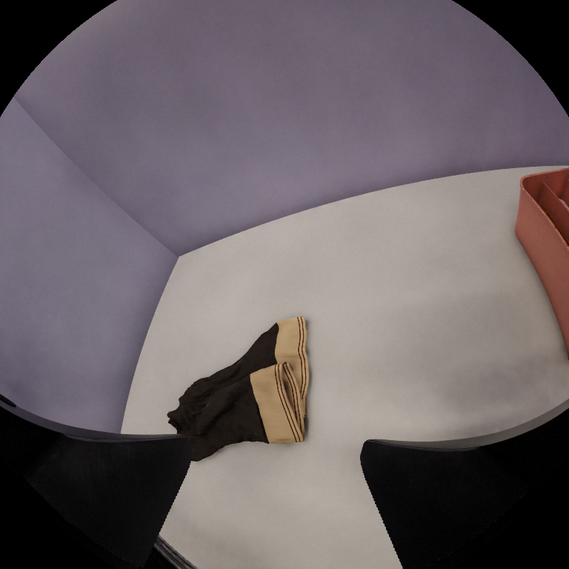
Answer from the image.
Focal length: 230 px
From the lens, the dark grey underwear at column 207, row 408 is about 274 mm away.
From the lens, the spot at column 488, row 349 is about 163 mm away.
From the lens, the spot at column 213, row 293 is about 455 mm away.
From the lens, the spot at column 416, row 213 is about 298 mm away.
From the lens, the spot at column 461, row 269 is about 221 mm away.
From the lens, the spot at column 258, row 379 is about 251 mm away.
